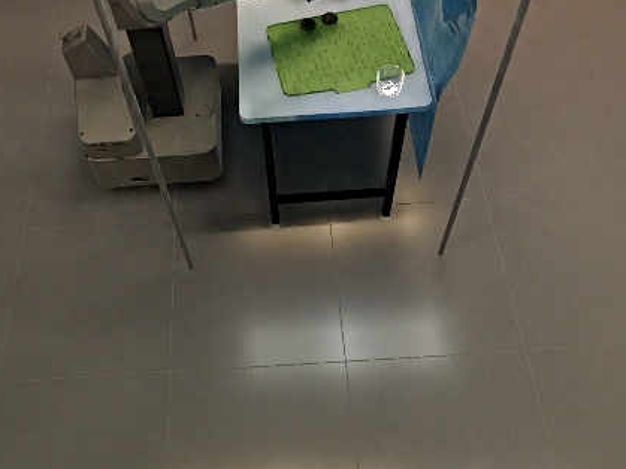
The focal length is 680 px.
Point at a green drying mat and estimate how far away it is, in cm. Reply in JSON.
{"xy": [326, 48], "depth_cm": 208.5}
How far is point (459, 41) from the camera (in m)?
1.746
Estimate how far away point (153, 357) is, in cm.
235.6
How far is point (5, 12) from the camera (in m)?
3.386
